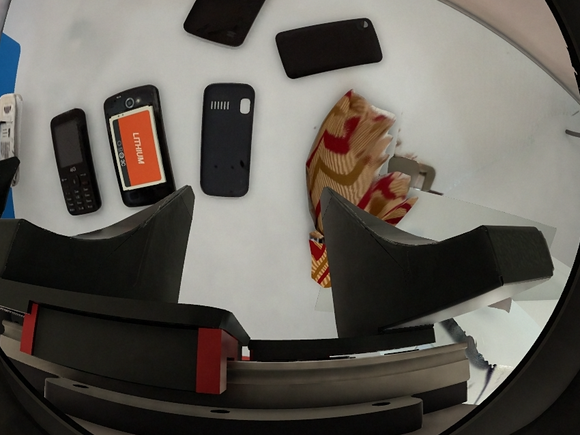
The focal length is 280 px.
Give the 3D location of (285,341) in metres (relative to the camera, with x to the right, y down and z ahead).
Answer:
(-0.001, 0.035, 0.074)

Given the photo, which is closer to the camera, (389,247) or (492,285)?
(492,285)

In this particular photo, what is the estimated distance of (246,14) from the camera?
0.775 ft

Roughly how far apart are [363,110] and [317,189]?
0.305ft

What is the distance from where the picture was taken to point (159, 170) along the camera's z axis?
0.273 metres

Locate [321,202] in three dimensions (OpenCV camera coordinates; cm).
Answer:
(1.7, -0.8, 15.2)

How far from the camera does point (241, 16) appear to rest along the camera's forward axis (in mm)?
237

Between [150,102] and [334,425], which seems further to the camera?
[150,102]

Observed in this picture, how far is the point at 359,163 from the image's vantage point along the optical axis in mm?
259

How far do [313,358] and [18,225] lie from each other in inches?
3.06

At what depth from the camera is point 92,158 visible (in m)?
0.265

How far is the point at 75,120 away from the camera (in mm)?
240

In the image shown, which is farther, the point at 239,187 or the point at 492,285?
the point at 239,187

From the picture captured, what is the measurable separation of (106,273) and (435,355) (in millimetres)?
77

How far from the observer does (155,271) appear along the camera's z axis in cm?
9.7

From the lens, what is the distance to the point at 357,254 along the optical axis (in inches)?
3.85

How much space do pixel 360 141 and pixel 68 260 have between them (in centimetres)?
25.3
